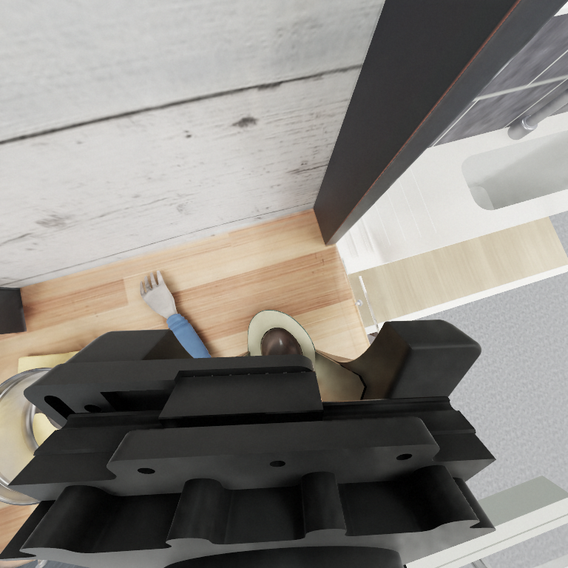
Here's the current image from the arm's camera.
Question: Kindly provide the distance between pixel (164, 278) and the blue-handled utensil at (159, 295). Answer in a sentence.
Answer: My estimate is 2.2 centimetres.

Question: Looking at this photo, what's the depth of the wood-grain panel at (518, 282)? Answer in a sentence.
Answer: It's 31.3 centimetres away.

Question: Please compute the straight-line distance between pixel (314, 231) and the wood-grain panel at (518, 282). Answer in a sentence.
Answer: I get 42.4 centimetres.

